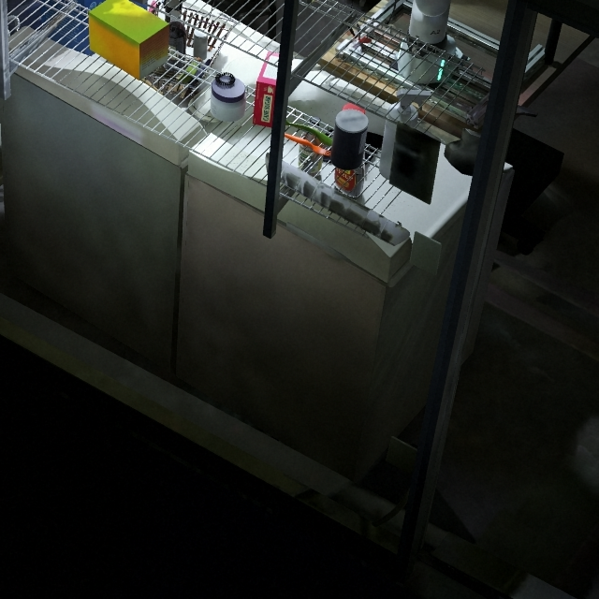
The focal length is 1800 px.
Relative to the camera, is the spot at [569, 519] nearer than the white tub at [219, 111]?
nope
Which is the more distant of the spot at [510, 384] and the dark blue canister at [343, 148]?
the spot at [510, 384]
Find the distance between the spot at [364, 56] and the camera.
17.9 feet
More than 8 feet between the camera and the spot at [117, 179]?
yep
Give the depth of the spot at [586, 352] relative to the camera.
19.3 feet
